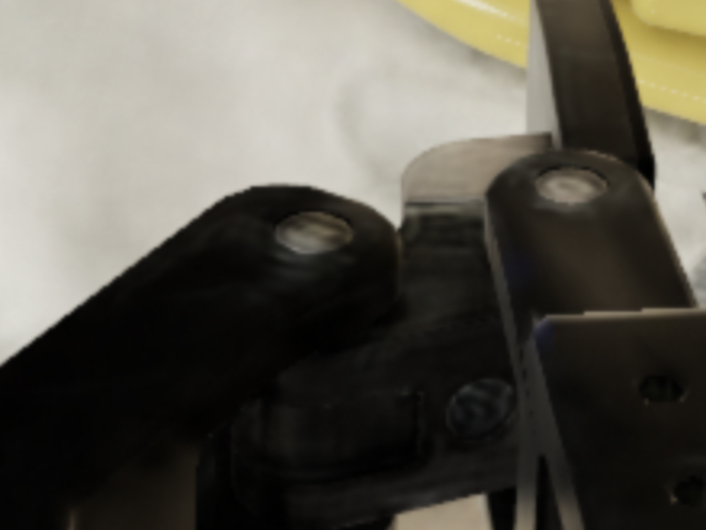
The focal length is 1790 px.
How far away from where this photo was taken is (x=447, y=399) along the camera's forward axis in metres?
0.123

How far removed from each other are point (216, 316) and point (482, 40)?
0.217 m

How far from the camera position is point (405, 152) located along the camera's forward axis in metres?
0.344

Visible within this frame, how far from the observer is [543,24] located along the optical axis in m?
0.153

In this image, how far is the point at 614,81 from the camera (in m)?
0.142

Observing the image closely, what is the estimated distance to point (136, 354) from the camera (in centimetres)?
10.7

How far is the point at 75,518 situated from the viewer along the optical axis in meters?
0.096

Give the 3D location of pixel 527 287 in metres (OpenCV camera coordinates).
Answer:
(0.011, 0.001, 0.112)

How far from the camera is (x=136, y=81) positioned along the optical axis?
345 mm

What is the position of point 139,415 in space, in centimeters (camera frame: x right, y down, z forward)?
(-1.2, 0.8, 10.2)

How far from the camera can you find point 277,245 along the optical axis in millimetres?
118

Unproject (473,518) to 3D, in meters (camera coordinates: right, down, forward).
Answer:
(0.026, 0.054, 0.387)

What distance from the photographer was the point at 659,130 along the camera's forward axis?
32.8 cm
